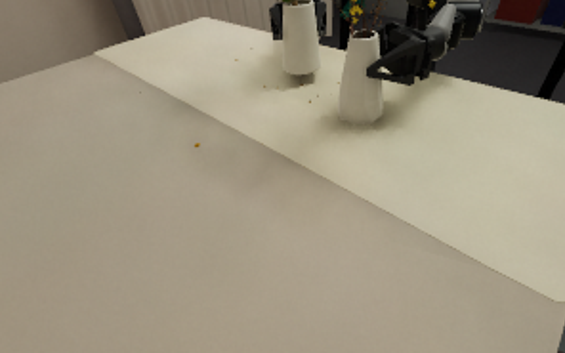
How far would I have to move to get from pixel (325, 269) to the white vase at (357, 105) in a straight line (m)?
Approximately 0.273 meters
What's the range from the camera to the white vase at (357, 105) (m)?
Approximately 0.476 meters
What is the depth value of pixel (115, 83) (m)?
Approximately 0.720 meters
How far is pixel (222, 124) from me, looking through this camera (m)?
Approximately 0.543 meters
Distance from camera to pixel (554, 67): does it exceed 2 meters? Yes or no?
No
Compare the depth of pixel (184, 256) and pixel (369, 115); which is closer to the camera?
Pixel (184, 256)
Pixel (554, 67) from pixel (222, 124), distance (m)?
Approximately 1.219 meters
Can you estimate how far pixel (184, 256) is from pixel (115, 83) (m)?
Approximately 0.560 meters
